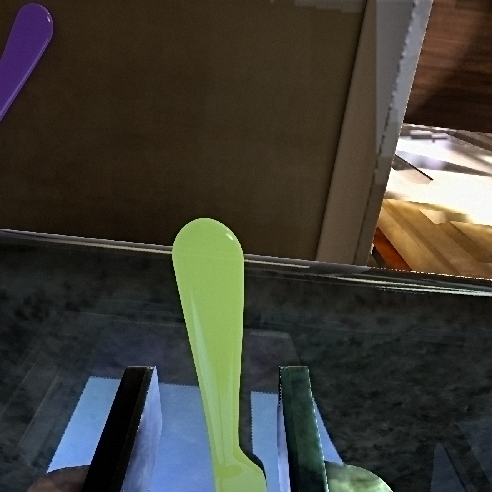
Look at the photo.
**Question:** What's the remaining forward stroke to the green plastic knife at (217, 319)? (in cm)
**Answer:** roughly 3.2 centimeters

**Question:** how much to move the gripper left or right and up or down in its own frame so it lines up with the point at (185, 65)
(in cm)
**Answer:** left 3.1 centimeters and up 5.5 centimeters

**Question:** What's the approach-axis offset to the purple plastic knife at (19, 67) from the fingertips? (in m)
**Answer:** roughly 0.215 meters

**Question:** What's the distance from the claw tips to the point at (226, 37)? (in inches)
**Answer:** roughly 9.3 inches

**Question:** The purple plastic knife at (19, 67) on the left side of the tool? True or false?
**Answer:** true

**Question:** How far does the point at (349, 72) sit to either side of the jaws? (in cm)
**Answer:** right 7.3 centimeters

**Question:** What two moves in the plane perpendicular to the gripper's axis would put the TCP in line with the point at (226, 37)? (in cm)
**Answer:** left 0.5 centimeters and up 7.1 centimeters

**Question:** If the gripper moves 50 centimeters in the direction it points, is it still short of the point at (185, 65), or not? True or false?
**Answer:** false

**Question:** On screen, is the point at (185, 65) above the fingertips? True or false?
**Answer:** true

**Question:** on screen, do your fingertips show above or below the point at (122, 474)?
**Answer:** above

